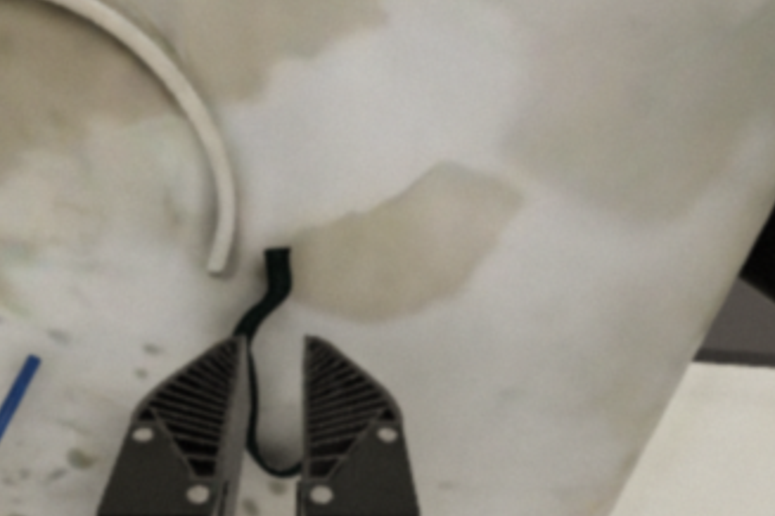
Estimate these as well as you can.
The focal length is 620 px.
<question>What is the forward (approach-axis) distance from the jaw tips to pixel (427, 95)? Answer in cm. Round it. Use a full sentence.</question>
<answer>The gripper's remaining advance to be level with pixel (427, 95) is 3 cm.</answer>
<question>What is the forward (approach-axis) distance from the jaw tips to pixel (697, 278)? Answer in cm. Round it. Use a full sentence.</question>
<answer>The gripper's remaining advance to be level with pixel (697, 278) is 3 cm.</answer>
<question>What is the forward (approach-axis) distance from the jaw tips to pixel (451, 41)? Answer in cm. Round it. Use a full sentence.</question>
<answer>The gripper's remaining advance to be level with pixel (451, 41) is 3 cm.</answer>
<question>the move, not forward, that aims the claw at pixel (697, 278)? Answer in cm. Round it. Use a full sentence.</question>
<answer>The planar move that aligns the end effector with pixel (697, 278) is 14 cm right and 2 cm up.</answer>
